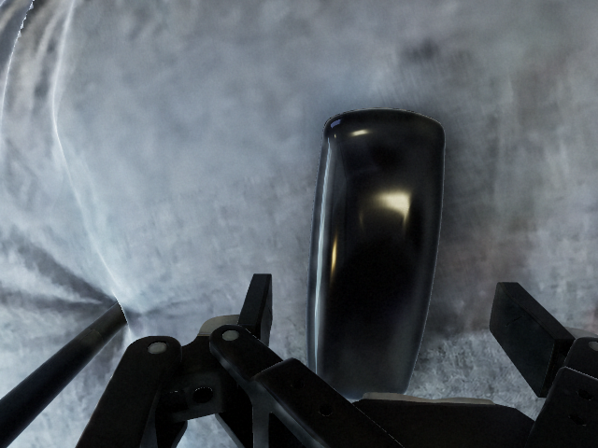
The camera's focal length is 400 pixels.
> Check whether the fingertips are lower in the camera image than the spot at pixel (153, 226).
Yes.
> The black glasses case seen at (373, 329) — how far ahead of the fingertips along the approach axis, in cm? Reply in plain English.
2.4 cm.
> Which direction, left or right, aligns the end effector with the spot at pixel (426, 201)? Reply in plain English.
The spot at pixel (426, 201)? right.
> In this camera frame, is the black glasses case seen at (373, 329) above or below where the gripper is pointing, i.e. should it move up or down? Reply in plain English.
Should be down.
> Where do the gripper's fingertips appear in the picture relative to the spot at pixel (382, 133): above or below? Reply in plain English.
The gripper's fingertips appear below the spot at pixel (382, 133) in the picture.
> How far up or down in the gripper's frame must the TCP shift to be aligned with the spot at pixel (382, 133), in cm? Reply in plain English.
Move the gripper 5.9 cm up.
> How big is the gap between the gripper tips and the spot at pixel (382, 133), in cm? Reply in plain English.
It's 6.6 cm.
